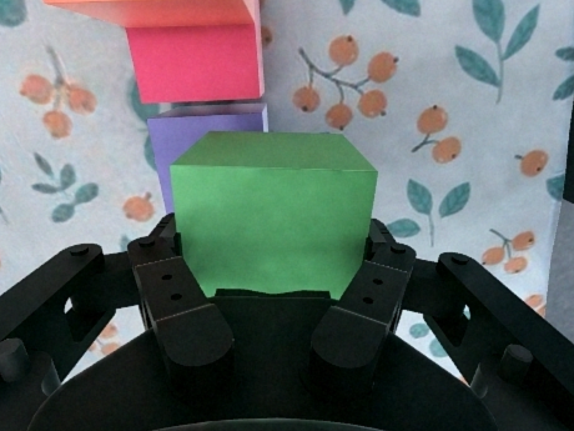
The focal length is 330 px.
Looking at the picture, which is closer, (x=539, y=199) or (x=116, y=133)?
(x=116, y=133)

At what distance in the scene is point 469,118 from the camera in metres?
0.27

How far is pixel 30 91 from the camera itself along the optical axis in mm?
261

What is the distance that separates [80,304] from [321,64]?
0.754 ft

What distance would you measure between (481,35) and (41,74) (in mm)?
329

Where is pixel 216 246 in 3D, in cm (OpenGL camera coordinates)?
(-2.6, -1.2, -12.0)

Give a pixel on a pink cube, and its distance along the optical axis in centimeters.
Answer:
[235,66], 19.3 centimeters

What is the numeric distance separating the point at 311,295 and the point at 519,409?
50 millimetres

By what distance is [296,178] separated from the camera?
11.1 cm

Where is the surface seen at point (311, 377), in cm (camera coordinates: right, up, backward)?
(0.5, -3.1, -6.1)

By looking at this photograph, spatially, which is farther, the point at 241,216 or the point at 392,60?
the point at 392,60

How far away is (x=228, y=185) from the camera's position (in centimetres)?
11.2

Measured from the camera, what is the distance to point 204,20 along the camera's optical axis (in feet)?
0.56

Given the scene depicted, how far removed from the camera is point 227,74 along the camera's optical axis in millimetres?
194

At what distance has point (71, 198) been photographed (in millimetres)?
295

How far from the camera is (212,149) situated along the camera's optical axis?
132 millimetres

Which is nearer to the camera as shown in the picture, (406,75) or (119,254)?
(119,254)

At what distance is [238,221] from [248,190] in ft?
0.04
